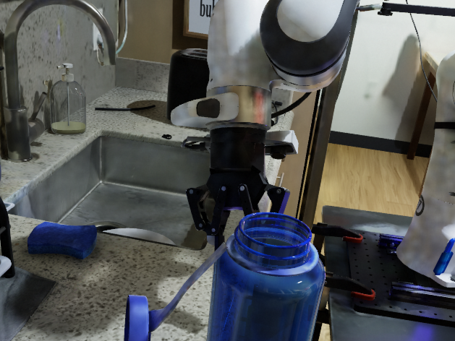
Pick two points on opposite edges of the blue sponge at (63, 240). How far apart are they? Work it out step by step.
Actual size ≈ 10.9 cm
Edges: (27, 238), (96, 242)
Size in the image = sqrt((96 - 27)^2 + (242 - 238)^2) = 69 px
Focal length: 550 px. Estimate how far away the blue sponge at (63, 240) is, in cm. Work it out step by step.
Distance from the camera = focal length * actual size / size in the image = 550 * 10.9 / 69 = 86.9 cm
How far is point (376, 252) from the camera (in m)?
1.143
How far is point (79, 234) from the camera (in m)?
0.919
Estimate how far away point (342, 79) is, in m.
2.377
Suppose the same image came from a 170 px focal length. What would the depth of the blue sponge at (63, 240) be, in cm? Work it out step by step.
Distance from the camera = focal length * actual size / size in the image = 170 * 10.9 / 69 = 26.9 cm
